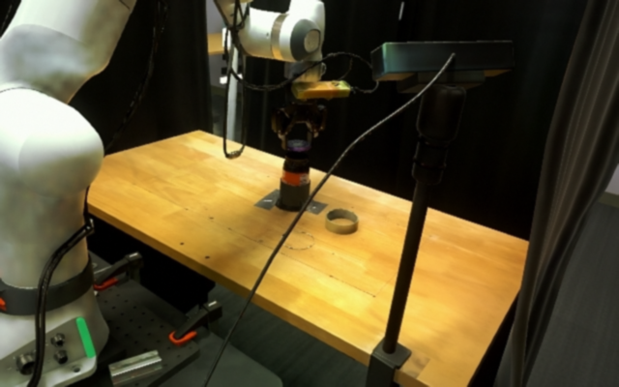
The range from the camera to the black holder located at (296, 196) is 1.24 metres.
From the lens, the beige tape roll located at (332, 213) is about 1.21 metres away.
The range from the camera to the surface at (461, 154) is 1.49 metres.
